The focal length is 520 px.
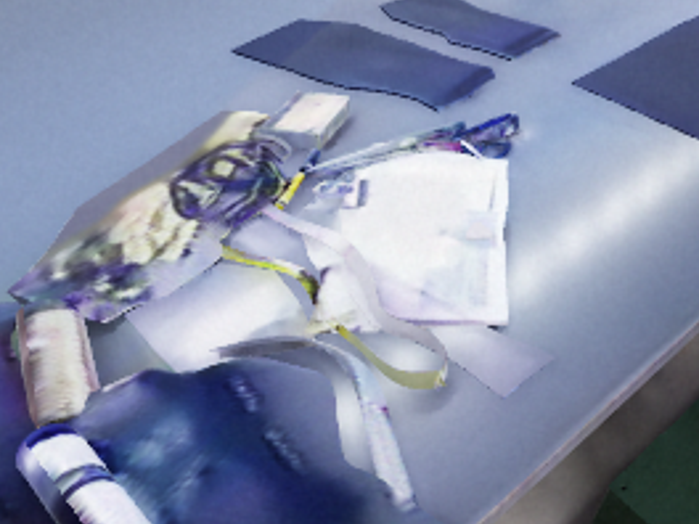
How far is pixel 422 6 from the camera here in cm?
112.3

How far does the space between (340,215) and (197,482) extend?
0.36m

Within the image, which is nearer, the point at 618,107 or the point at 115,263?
the point at 115,263

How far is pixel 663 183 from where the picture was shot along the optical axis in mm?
615

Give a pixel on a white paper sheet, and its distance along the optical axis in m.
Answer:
(427, 231), 0.615 m

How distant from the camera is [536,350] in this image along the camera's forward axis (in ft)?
1.53

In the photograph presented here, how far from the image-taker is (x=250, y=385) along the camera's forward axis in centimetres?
48.1

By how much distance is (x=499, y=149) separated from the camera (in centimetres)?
72.6

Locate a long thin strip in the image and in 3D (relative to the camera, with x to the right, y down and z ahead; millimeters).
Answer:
(361,271), at (23, 19, 571)

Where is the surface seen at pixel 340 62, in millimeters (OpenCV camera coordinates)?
(5, -329, 984)

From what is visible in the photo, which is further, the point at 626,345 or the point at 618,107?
the point at 618,107

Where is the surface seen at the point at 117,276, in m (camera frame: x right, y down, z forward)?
(-0.238, 0.028, 0.625)

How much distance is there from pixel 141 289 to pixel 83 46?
78.3cm

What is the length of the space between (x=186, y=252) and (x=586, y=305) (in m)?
0.44

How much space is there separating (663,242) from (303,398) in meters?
0.43

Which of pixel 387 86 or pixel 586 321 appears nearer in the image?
pixel 586 321

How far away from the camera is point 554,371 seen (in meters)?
0.45

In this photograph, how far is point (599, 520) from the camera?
37.09 inches

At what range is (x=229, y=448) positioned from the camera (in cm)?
42.2
